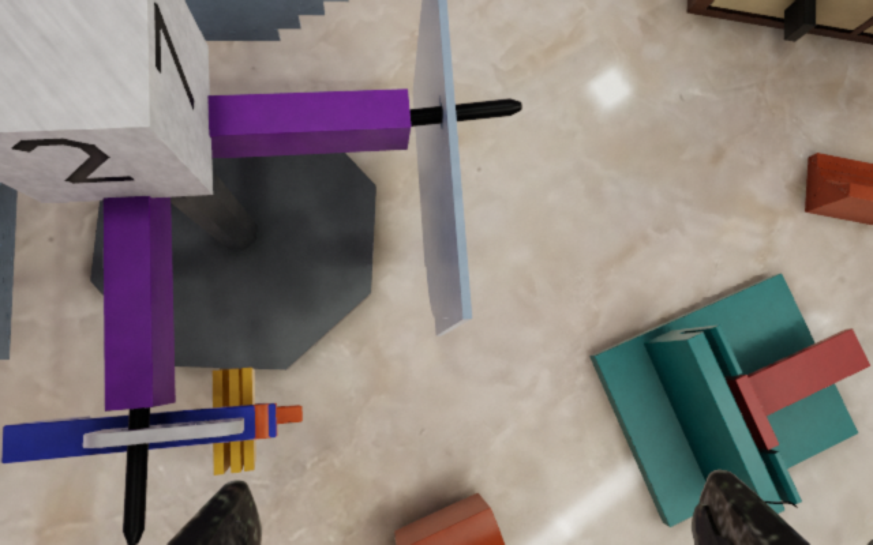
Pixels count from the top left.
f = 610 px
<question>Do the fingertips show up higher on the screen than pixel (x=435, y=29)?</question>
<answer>No.</answer>
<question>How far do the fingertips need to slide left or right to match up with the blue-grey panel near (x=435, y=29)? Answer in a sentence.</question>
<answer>The left/right gap between the gripper fingers and the blue-grey panel near (x=435, y=29) measures 11 mm to the left.</answer>
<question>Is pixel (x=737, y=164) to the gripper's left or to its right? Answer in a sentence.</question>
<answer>The lateral correction needed for pixel (x=737, y=164) is to the right.</answer>
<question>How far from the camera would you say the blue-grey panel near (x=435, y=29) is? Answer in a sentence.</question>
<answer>Measured from the camera, the blue-grey panel near (x=435, y=29) is 219 mm away.</answer>
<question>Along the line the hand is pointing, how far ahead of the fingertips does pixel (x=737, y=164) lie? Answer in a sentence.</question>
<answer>Pixel (x=737, y=164) lies ahead of the gripper tips, along the gripper axis, by 330 mm.</answer>
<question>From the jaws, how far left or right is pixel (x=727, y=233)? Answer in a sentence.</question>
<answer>With respect to the gripper tips, the lateral displacement of pixel (x=727, y=233) is 179 mm to the right.</answer>
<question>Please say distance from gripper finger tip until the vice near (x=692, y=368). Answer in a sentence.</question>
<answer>The vice sits 270 mm from the gripper's fingertips.</answer>
